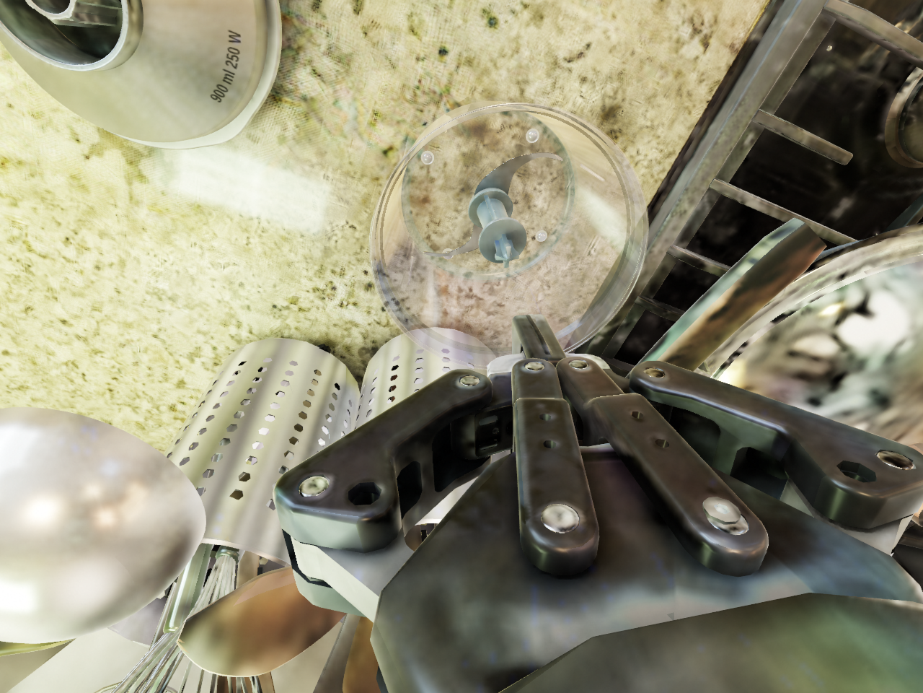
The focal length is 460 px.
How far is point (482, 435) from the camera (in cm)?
12.0
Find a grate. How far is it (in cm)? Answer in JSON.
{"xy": [781, 70], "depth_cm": 26.4}
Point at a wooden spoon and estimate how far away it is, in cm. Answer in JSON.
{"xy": [245, 632], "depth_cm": 18.2}
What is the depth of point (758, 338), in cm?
27.1
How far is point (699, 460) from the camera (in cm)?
8.3
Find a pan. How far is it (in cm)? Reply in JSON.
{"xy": [747, 279], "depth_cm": 21.4}
